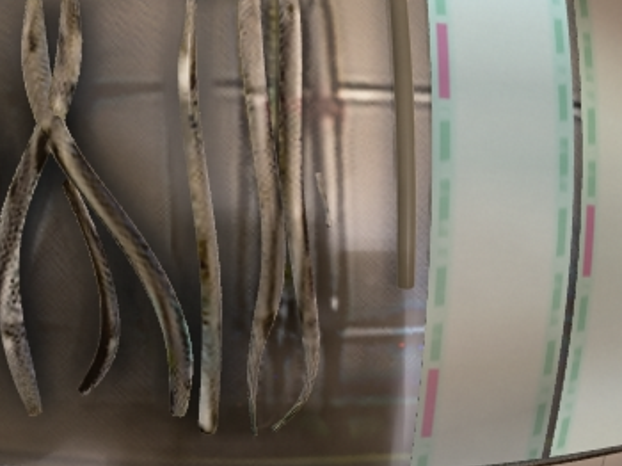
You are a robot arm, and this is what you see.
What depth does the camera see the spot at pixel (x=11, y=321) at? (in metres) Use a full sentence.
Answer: The camera is separated from the spot at pixel (x=11, y=321) by 0.137 metres.
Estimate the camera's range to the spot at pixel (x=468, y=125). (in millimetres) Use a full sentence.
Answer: Along the camera's viewing axis, the spot at pixel (x=468, y=125) is 154 millimetres out.
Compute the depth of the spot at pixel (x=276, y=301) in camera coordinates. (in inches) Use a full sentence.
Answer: The spot at pixel (x=276, y=301) has a depth from the camera of 5.8 inches.
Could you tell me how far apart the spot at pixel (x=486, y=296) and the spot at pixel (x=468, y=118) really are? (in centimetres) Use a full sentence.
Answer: The spot at pixel (x=486, y=296) and the spot at pixel (x=468, y=118) are 5.3 centimetres apart.
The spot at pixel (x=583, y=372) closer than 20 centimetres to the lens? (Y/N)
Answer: Y
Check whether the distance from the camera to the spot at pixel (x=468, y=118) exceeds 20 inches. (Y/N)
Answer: N
